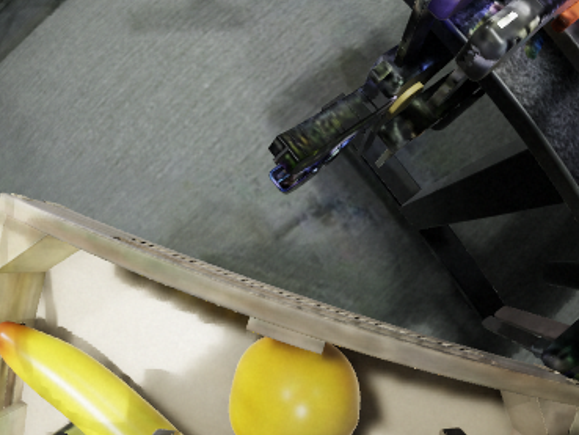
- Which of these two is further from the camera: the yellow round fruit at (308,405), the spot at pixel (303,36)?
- the spot at pixel (303,36)
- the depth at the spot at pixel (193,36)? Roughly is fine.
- 100 cm
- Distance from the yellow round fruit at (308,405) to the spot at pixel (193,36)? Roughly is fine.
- 105 cm
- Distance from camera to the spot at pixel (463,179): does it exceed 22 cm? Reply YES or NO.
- YES
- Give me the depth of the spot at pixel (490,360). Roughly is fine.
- 17 cm
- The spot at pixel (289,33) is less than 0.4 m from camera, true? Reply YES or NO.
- NO
